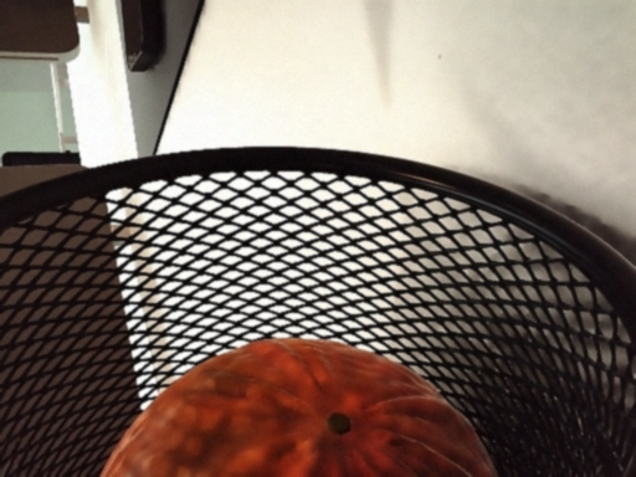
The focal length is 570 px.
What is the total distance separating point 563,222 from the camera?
0.251ft

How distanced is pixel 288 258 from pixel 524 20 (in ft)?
0.403

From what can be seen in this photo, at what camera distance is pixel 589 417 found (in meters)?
0.063

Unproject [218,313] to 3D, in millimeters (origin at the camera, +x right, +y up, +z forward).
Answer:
(-53, -40, 301)

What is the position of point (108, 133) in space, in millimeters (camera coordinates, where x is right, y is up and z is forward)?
(-276, 138, 749)

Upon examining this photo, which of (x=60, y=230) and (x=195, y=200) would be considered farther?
(x=195, y=200)

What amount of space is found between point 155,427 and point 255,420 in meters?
0.016

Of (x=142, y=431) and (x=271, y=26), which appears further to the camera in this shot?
(x=271, y=26)

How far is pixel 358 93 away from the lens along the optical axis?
0.142 meters

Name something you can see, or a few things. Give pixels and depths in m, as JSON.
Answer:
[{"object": "black mesh pen holder", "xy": [620, 276], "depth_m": 0.064}]

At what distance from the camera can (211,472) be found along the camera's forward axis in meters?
0.071

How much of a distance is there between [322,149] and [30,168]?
641 millimetres

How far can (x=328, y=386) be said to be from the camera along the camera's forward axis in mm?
83

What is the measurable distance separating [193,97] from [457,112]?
0.219 m

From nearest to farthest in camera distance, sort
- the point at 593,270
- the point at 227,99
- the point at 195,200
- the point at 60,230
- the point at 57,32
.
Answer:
the point at 593,270
the point at 60,230
the point at 227,99
the point at 195,200
the point at 57,32

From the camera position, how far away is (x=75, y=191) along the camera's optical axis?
8.9cm

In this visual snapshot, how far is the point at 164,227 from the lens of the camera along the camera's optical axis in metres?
0.102

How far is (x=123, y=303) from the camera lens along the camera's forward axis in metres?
0.102
